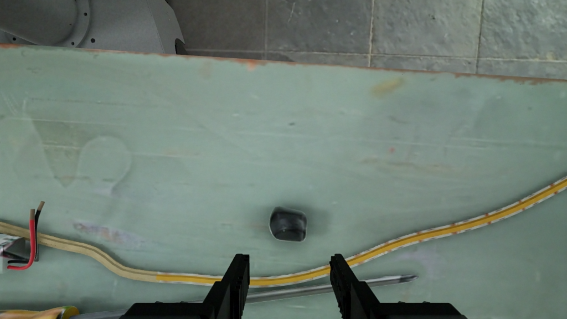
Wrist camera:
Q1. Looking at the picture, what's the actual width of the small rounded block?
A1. roughly 27 mm

